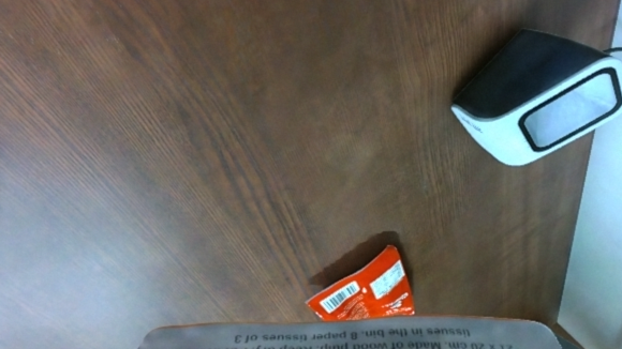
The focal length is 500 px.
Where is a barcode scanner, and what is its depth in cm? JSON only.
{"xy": [574, 76], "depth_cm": 39.1}
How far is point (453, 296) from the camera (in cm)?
72.6
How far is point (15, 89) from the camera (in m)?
0.273
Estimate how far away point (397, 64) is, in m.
0.399
